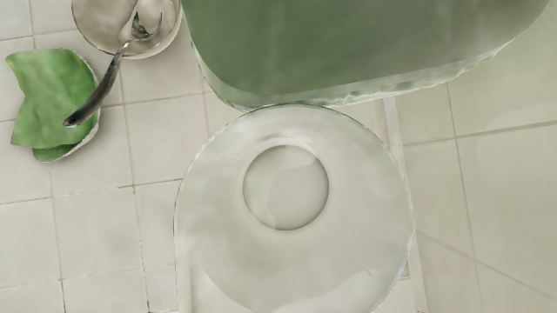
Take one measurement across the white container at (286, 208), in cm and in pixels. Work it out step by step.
Actual size ~ 13.8 cm
Endpoints: (174, 208), (412, 208)
Size in the image = 412 - 174 = 238 px
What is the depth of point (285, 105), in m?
0.147
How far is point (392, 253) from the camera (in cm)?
15.8
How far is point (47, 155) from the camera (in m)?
0.344
